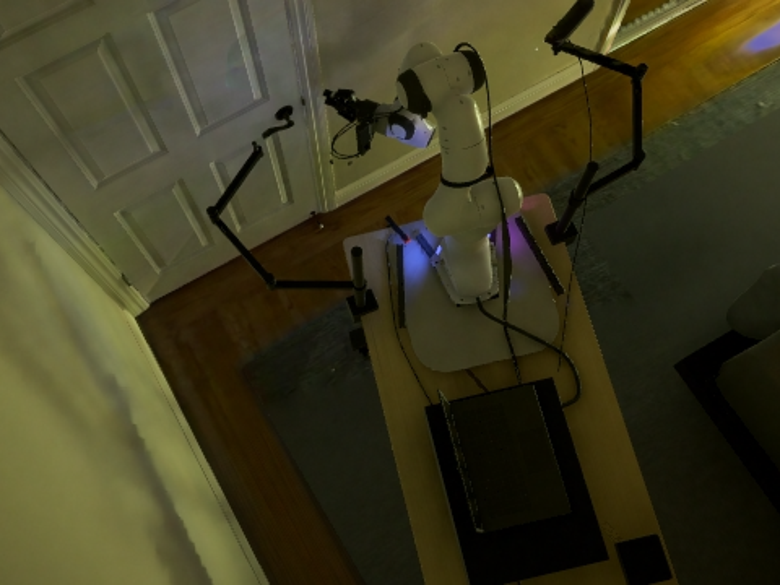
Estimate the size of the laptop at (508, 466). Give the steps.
Real size ≈ 33.5 cm
Opposite edges: (489, 394), (523, 522)
Size in pixels = √((523 − 489)² + (522 − 394)²) = 132 px
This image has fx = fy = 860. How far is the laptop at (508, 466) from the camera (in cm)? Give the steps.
Depth = focal length × real size ÷ size in pixels = 860 × 33.5 ÷ 132 = 218.3 cm
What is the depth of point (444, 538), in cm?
227.9
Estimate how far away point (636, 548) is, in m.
2.196
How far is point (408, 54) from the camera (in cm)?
211.8
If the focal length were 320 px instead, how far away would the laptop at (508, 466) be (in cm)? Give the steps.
Depth = focal length × real size ÷ size in pixels = 320 × 33.5 ÷ 132 = 81.2 cm
